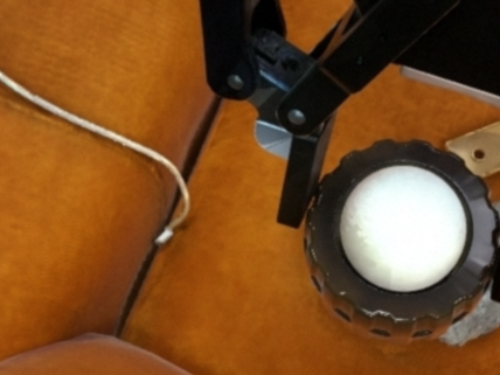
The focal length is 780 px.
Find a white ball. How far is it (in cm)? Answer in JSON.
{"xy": [405, 233], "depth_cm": 21.6}
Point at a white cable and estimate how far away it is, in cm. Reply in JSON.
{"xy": [181, 183], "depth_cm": 64.4}
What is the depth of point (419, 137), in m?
0.696
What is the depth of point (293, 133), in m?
0.210
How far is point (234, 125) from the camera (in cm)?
71.0
